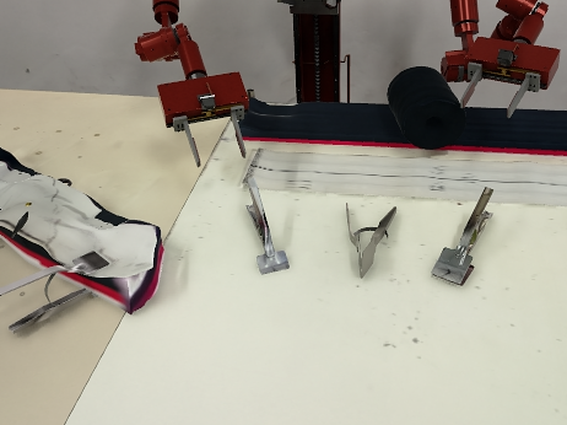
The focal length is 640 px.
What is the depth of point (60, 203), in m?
1.156
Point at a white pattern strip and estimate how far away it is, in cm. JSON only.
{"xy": [508, 175], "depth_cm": 131.9}
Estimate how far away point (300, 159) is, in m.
1.389
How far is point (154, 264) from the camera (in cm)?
105.1
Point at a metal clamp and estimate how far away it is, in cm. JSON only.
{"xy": [443, 268], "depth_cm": 106.6}
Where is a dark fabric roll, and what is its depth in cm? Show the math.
Pixel: (441, 120)
Edge pixels: (406, 69), (445, 145)
Apparent span = sqrt((445 - 406)**2 + (145 - 69)**2) = 85 px
Actual span ~ 19.3 cm
Distance = focal length * actual span / apparent span = 640 * 19.3 / 85 = 145.3 cm
